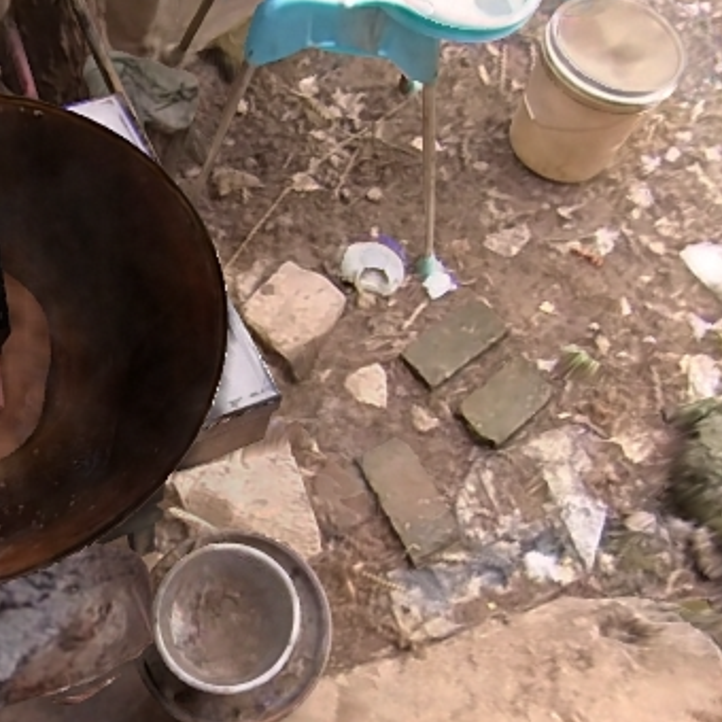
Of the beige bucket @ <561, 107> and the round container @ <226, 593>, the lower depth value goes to the round container.
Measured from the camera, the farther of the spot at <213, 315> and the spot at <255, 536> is the spot at <255, 536>.
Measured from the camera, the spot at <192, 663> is 118.5 cm away.
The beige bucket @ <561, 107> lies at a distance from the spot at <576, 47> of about 12.6 cm.
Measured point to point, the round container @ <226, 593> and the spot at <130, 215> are 57.2 cm apart.
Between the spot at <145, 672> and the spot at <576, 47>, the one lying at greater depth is the spot at <576, 47>.
